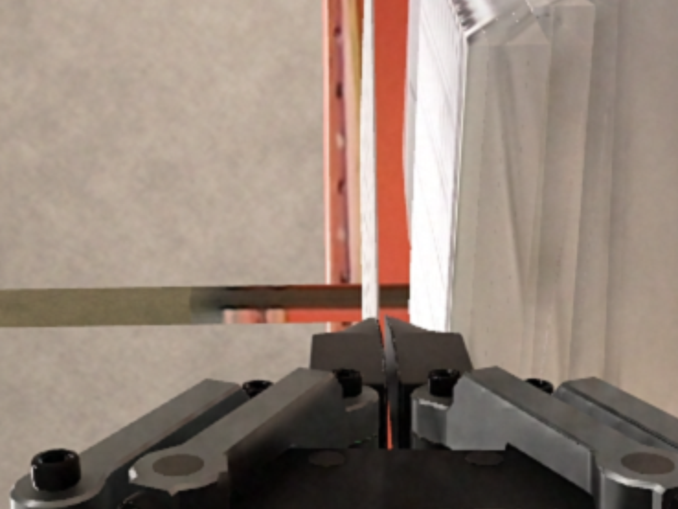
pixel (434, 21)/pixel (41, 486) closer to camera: pixel (41, 486)
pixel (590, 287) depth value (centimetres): 43.3
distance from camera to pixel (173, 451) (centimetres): 13.0
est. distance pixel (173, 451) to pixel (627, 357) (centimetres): 34.4
